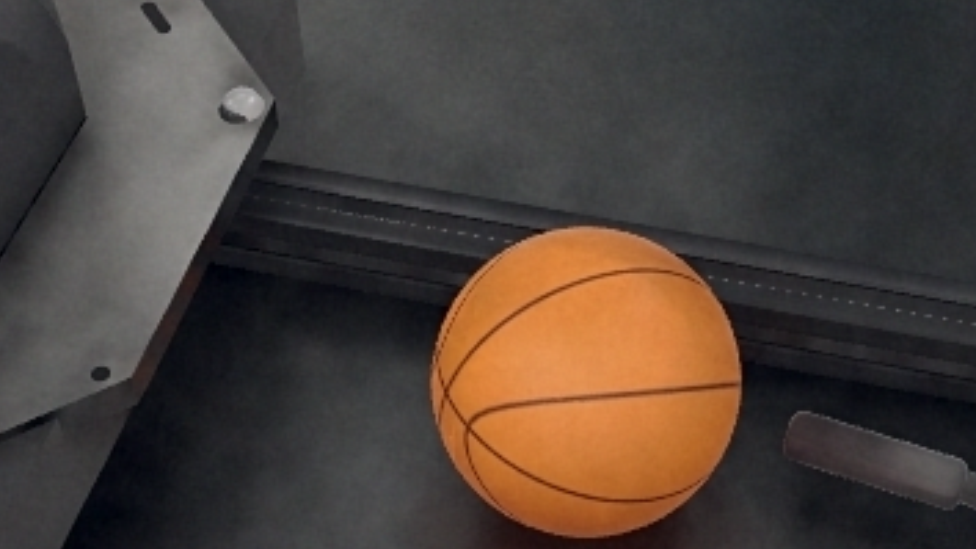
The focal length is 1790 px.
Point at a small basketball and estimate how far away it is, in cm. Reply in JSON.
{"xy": [629, 343], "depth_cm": 34.3}
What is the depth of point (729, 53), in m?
0.491
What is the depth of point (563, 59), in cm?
49.0
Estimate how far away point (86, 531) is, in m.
0.387
